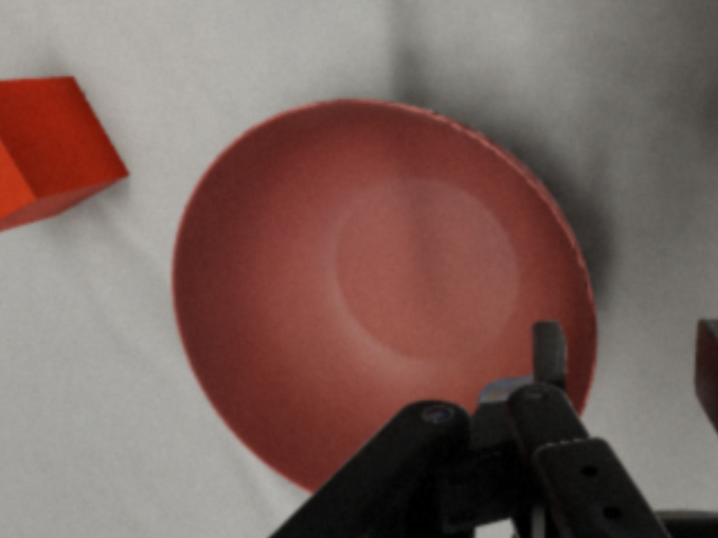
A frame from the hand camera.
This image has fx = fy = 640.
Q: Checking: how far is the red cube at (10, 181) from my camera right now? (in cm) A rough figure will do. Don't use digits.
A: Thirty-two centimetres.
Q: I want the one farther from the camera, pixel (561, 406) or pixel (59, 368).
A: Pixel (59, 368).
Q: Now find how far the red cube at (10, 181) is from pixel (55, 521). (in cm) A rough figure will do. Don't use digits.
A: Twenty-five centimetres.
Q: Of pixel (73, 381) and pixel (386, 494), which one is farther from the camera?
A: Pixel (73, 381).
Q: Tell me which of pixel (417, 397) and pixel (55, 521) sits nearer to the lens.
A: Pixel (417, 397).
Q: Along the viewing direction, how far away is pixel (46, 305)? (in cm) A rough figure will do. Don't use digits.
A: Forty-one centimetres.
